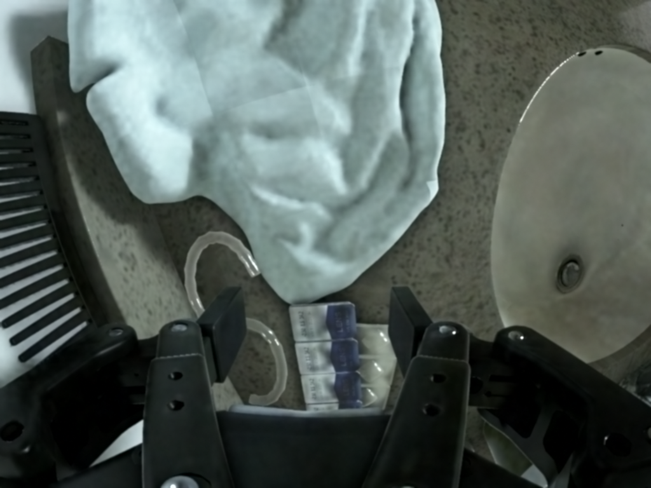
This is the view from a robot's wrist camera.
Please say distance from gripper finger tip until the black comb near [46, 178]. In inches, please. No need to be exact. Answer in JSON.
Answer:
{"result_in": 6}
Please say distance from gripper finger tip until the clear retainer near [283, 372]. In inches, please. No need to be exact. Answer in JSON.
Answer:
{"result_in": 5}
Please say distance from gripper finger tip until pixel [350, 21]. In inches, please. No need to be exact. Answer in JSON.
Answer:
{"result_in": 6}
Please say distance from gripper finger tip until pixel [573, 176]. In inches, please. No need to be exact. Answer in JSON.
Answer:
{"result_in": 17}
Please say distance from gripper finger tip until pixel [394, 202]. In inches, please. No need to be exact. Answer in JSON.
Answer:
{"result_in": 4}
